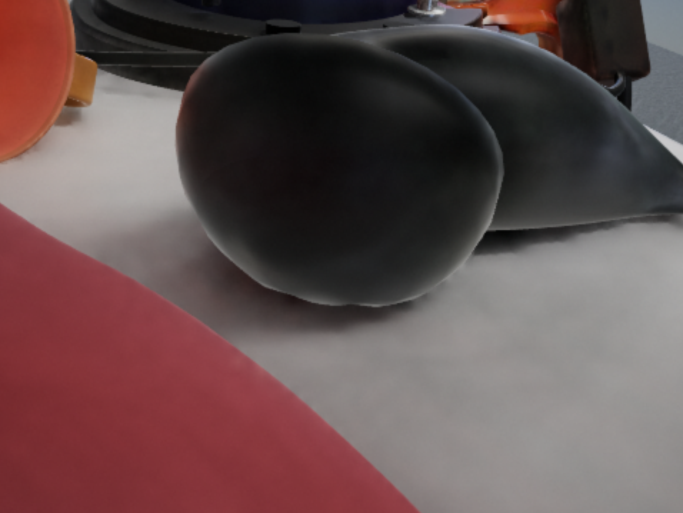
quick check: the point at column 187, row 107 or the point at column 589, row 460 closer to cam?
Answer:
The nearer one is the point at column 589, row 460.
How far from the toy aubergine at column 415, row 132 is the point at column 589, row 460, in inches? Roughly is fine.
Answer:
roughly 2 inches
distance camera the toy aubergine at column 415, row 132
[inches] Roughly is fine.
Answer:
Approximately 5 inches.
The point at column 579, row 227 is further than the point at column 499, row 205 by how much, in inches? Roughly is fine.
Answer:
My estimate is 1 inch.
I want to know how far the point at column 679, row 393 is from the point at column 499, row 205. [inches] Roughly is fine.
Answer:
They're about 2 inches apart.
